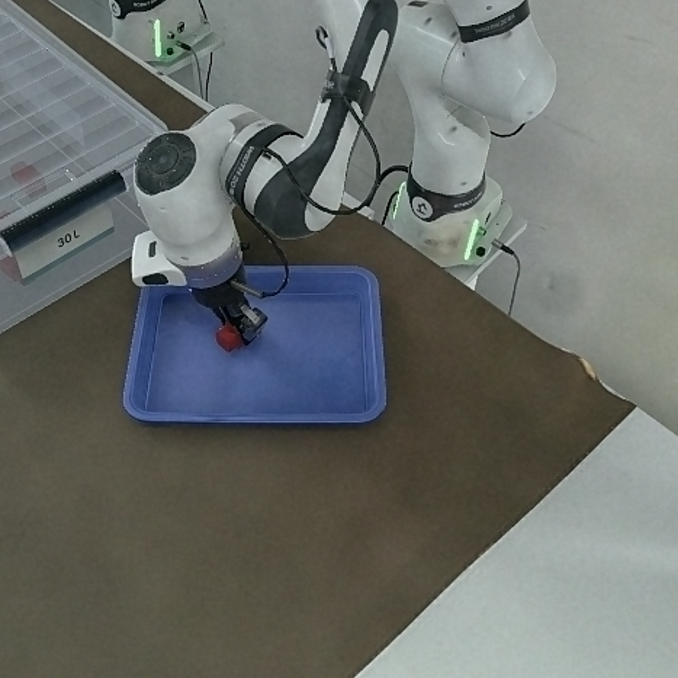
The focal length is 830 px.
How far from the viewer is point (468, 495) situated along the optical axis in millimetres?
1018

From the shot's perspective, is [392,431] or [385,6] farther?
[392,431]

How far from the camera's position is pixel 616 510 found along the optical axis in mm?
1020

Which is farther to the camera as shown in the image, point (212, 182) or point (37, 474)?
point (37, 474)

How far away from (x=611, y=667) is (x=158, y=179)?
69.1 centimetres

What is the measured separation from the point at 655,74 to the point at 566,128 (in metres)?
0.22

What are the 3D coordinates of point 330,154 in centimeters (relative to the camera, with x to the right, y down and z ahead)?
(-1.0, -18.5, 84.2)

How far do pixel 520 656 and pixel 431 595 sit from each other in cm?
10.9

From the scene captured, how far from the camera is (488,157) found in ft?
6.16

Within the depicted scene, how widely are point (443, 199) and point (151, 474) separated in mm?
616

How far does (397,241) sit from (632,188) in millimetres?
620

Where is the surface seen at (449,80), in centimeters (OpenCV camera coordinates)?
(14.7, -34.9, 115.1)

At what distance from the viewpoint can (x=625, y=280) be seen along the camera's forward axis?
5.905 ft

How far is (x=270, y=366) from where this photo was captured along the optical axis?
1.12 metres

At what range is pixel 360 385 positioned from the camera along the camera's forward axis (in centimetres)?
110.3

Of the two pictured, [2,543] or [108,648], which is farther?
[2,543]

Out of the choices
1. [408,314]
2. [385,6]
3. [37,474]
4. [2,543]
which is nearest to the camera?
[385,6]

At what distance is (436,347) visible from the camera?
116.4 cm

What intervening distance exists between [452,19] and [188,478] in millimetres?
703

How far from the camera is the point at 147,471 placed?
101.2cm

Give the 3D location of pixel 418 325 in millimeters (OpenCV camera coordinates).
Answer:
(111, -18, 1188)

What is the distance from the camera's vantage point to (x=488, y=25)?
3.489 feet

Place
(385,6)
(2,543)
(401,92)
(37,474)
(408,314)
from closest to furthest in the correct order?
(385,6)
(2,543)
(37,474)
(408,314)
(401,92)
